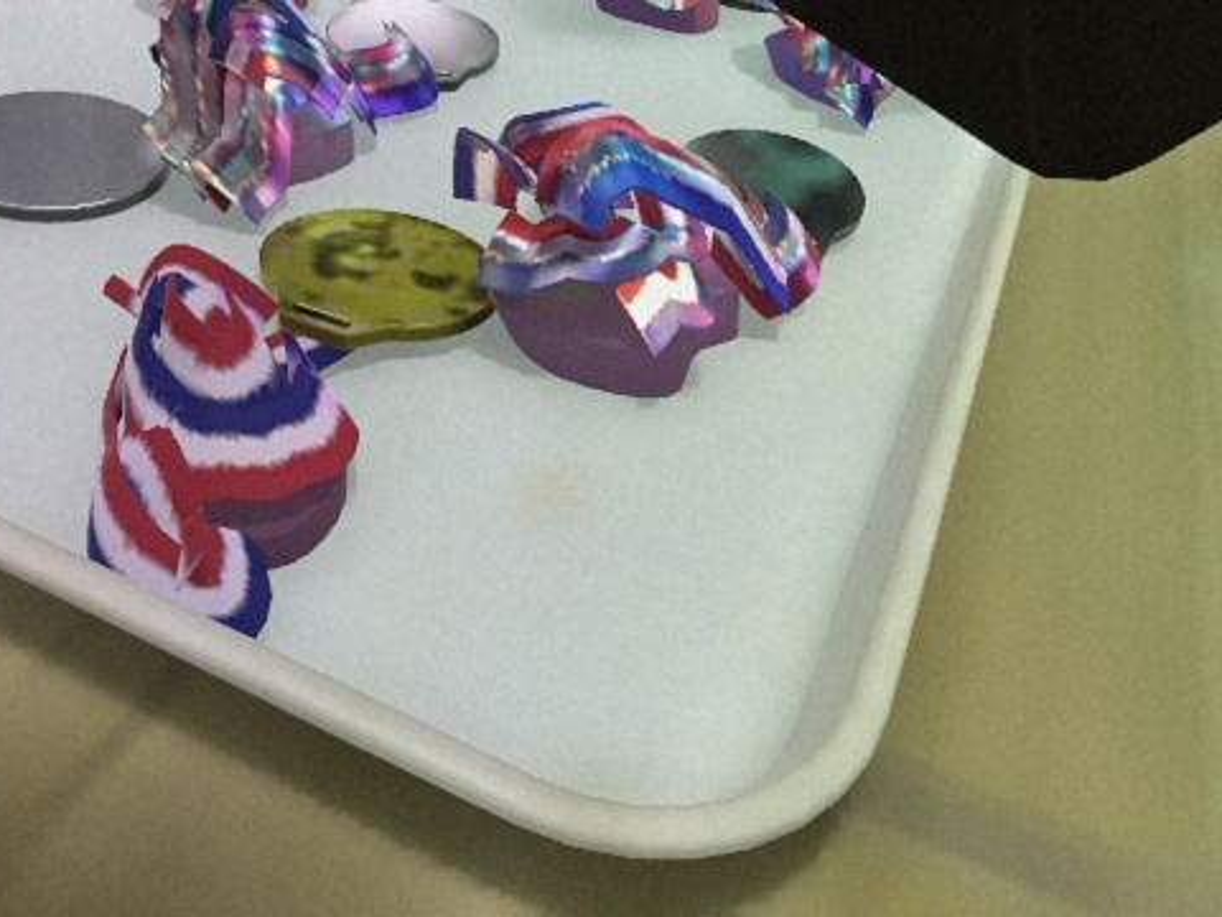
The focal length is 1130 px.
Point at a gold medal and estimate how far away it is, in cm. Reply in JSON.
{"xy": [189, 497], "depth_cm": 13.2}
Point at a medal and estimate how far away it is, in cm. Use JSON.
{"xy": [655, 301], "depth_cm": 16.9}
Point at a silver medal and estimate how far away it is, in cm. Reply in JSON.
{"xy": [227, 143], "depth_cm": 19.7}
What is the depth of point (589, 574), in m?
0.147
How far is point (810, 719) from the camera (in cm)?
12.8
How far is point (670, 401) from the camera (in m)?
0.177
